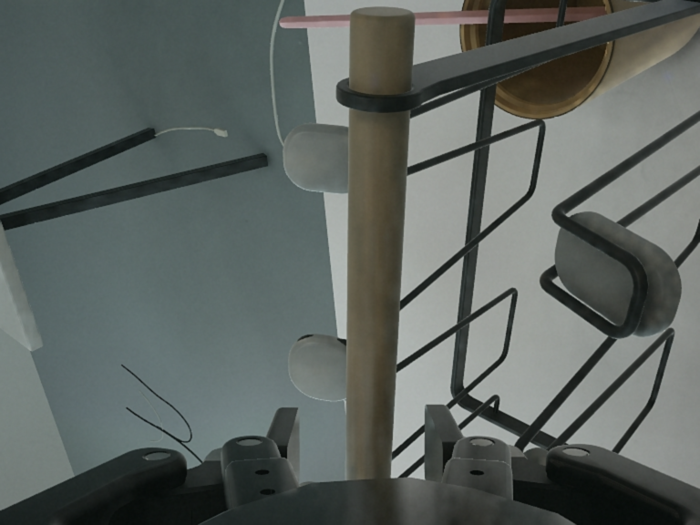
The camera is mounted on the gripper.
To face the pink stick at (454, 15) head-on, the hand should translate 49 mm right and 164 mm up.
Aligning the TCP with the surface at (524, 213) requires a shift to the right.
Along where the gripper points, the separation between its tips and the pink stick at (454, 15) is 163 mm.
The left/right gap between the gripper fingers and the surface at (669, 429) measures 239 mm right.
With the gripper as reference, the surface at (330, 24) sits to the left.
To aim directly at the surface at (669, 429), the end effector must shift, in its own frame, down.
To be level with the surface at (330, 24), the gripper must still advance 143 mm.
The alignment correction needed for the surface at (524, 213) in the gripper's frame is 131 mm right and 68 mm up.
